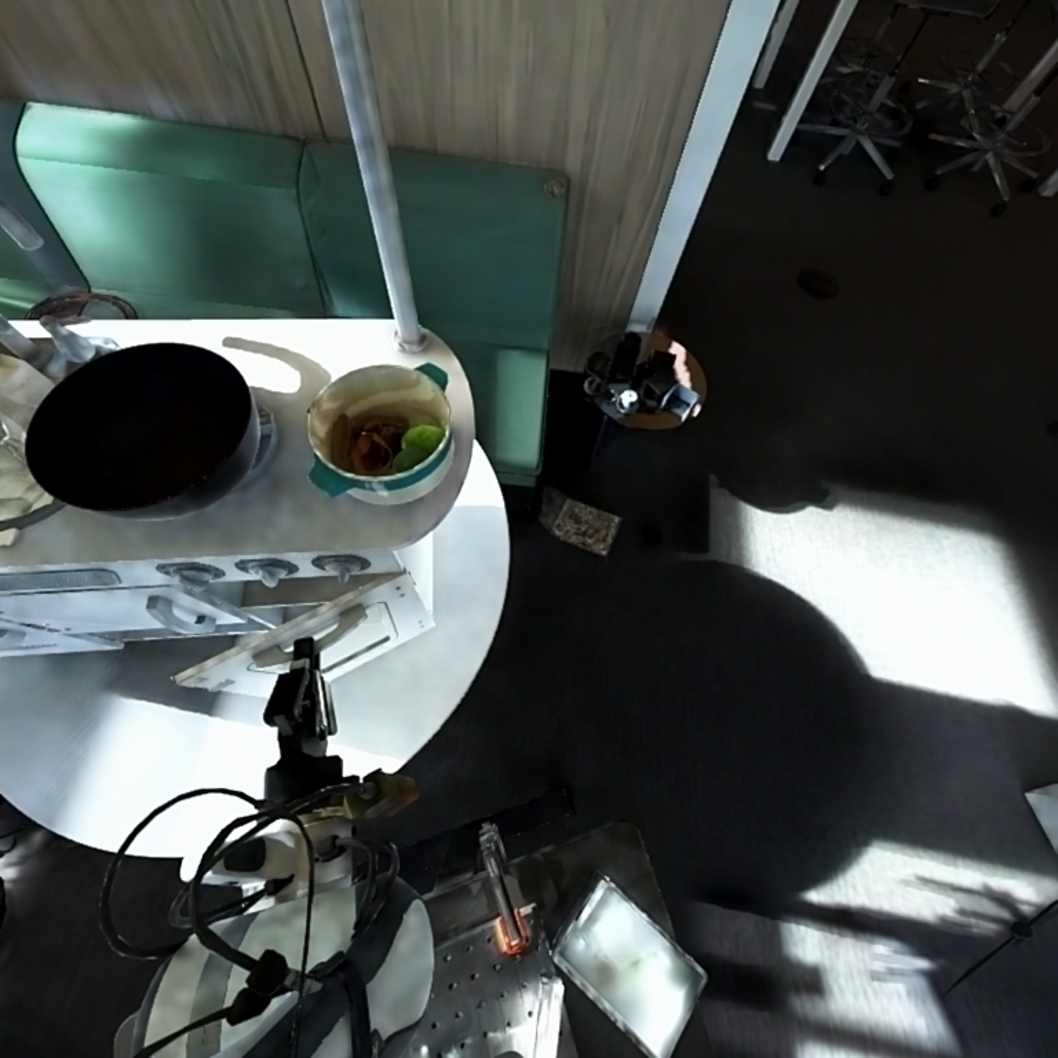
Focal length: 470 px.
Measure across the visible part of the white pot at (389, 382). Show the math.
Physical size ≈ 12.4 cm
Edge pixels: (308, 436), (452, 432)
Apparent size = √((452 − 308)² + (436 − 432)²) = 144 px
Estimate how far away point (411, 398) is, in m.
0.472
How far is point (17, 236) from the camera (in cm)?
44.8
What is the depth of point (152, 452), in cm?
44.4
